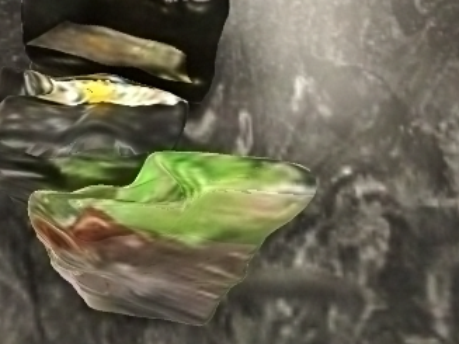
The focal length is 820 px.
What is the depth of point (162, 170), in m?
0.439
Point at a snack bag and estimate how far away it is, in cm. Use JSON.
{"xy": [183, 204], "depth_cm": 43.4}
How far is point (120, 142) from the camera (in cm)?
44.2
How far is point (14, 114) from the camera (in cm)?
44.9
